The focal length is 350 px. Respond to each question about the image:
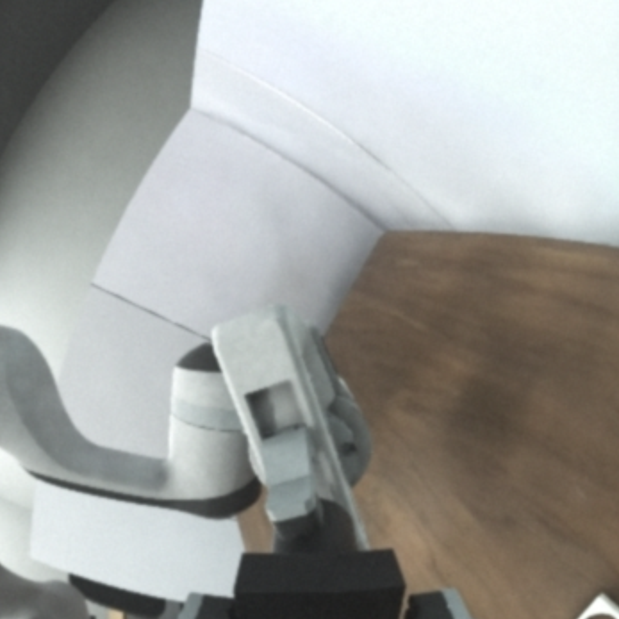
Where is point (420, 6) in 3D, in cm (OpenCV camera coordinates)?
(7.9, -23.1, 18.1)

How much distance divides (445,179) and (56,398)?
1.660 ft

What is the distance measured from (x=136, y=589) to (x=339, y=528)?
1.029m

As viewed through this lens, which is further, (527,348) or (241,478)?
(527,348)

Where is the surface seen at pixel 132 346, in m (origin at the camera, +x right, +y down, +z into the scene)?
(-0.336, 0.061, 0.596)

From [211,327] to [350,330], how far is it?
26.3 centimetres

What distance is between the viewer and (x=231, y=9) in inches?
10.30

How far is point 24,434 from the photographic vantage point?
20.6 centimetres

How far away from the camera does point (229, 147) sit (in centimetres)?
59.5

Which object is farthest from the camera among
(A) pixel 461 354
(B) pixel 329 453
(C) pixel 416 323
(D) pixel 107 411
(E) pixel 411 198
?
(D) pixel 107 411

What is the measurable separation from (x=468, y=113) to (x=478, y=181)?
113mm

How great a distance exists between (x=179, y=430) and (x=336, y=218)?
1.726ft

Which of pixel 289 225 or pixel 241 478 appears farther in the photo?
pixel 289 225

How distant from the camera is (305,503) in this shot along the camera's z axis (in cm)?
10.4

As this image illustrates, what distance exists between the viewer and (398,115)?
337 mm

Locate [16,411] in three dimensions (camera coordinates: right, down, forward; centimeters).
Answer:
(-24.1, 7.1, 20.2)

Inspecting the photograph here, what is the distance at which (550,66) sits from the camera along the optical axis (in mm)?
164

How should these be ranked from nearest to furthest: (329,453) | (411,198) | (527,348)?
(329,453), (527,348), (411,198)

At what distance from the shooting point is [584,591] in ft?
0.454

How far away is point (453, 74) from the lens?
0.234 metres

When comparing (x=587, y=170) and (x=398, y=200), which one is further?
(x=398, y=200)

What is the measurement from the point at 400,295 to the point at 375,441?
0.241m

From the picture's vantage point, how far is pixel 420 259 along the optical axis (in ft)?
1.822
